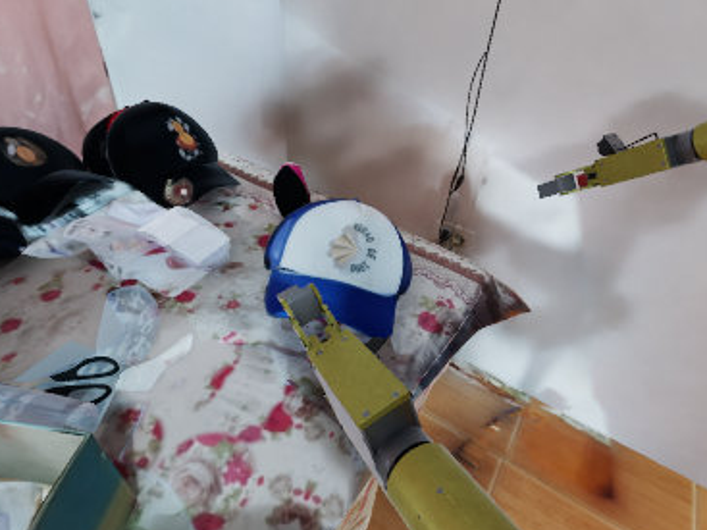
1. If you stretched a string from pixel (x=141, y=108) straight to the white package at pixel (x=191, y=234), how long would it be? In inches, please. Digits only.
11.6
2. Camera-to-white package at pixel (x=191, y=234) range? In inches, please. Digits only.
25.8
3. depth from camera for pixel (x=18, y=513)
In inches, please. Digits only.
13.3
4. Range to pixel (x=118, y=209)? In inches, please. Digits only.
27.7
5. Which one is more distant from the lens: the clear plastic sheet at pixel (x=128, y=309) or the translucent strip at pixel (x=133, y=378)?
clear plastic sheet
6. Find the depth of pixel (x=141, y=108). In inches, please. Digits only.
30.0
